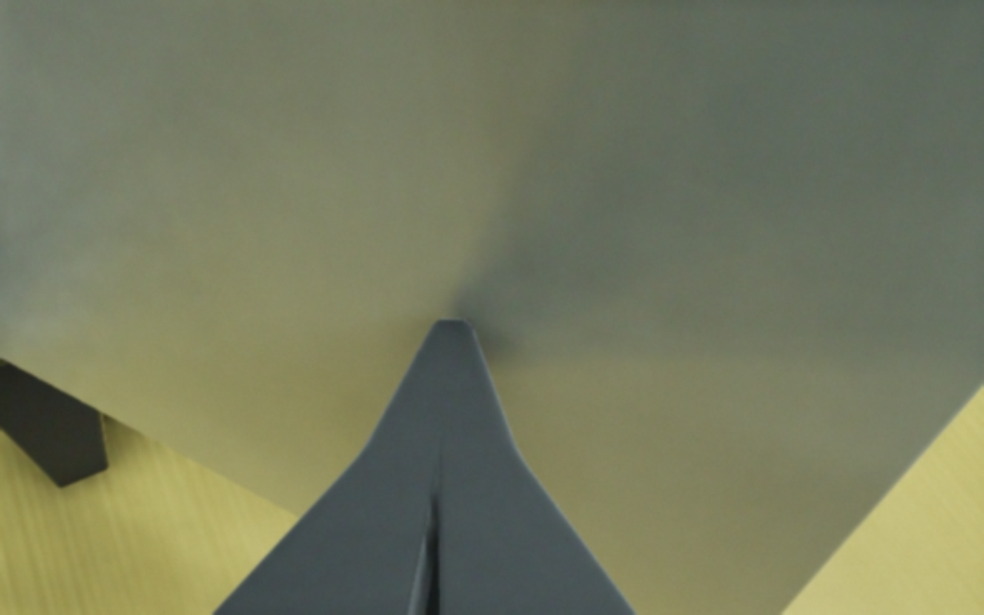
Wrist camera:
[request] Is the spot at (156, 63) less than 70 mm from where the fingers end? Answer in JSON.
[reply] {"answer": true}
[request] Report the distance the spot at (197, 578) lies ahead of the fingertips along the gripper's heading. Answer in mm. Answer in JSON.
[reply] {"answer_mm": 99}
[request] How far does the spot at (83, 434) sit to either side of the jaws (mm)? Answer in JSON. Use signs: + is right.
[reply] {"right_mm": -140}
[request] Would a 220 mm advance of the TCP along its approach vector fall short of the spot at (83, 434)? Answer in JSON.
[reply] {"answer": false}
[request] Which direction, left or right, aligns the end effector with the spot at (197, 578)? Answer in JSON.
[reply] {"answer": "left"}
